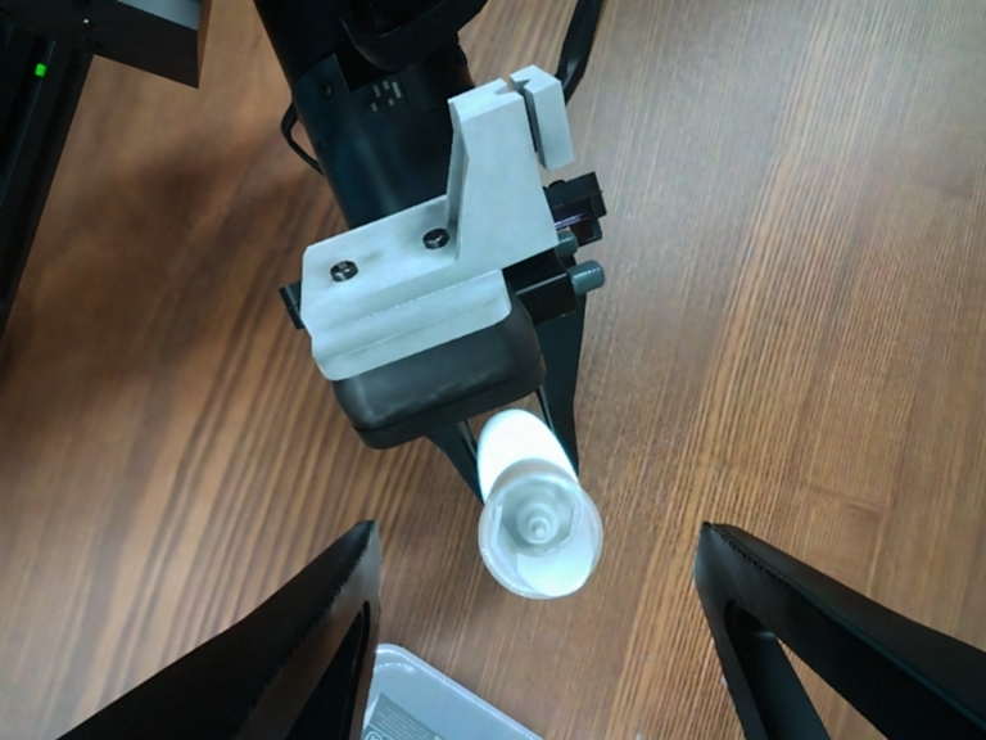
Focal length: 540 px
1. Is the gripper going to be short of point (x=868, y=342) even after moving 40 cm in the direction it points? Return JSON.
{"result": false}
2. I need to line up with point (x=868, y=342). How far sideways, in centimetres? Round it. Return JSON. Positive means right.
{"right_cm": 18}
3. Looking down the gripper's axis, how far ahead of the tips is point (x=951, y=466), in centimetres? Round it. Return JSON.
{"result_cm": 15}
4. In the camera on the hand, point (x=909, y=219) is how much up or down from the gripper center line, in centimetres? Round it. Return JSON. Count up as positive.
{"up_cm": 3}
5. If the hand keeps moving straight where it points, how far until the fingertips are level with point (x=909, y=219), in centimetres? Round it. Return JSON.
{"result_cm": 20}
